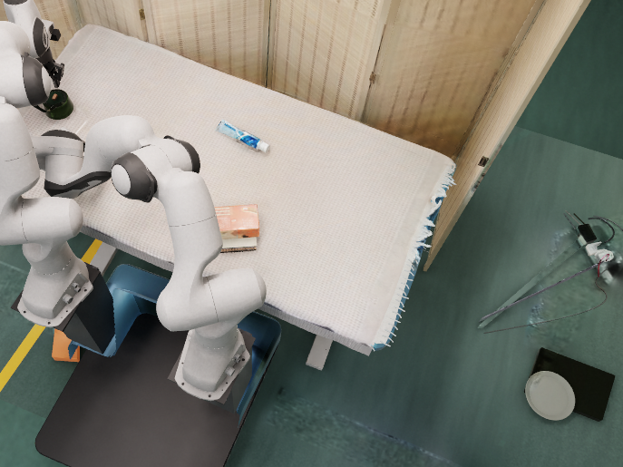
Please work out how wide the flat black rectangle at pixel (571, 385) is.
1) 0.6 m
2) 0.3 m
3) 0.2 m
4) 1.2 m
2
How far does the camera sit from the flat black rectangle at pixel (571, 385)?
1) 5.2 m
2) 2.5 m
3) 3.6 m
4) 1.7 m
2
